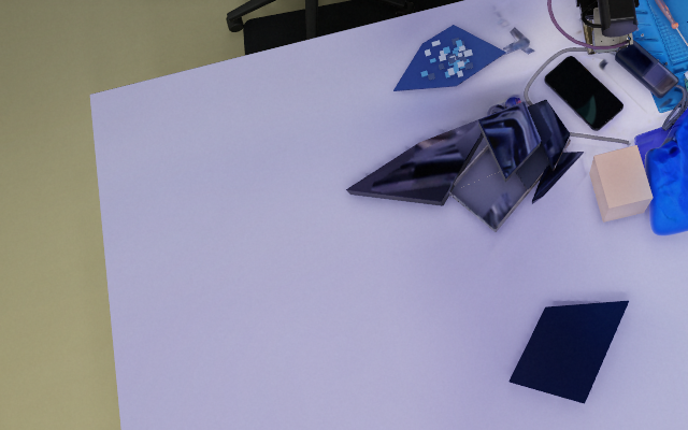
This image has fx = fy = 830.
Q: Camera-to-black phone near (x=592, y=98) range?
A: 1.61 m
Q: camera to the point at (x=221, y=54) longer than camera to the beige carton near (x=622, y=169)?
A: Yes
Q: Quick one: depth of the point at (x=526, y=367)?
A: 1.51 m
Q: Checking: how far is the point at (x=123, y=15) from my camera right now?
A: 2.76 m
Q: What is the Euclidean distance between the beige carton near (x=622, y=169) and the black phone near (x=592, y=98)?
A: 0.21 m
Q: Estimate the distance from the camera to the point at (x=646, y=198).
A: 1.44 m
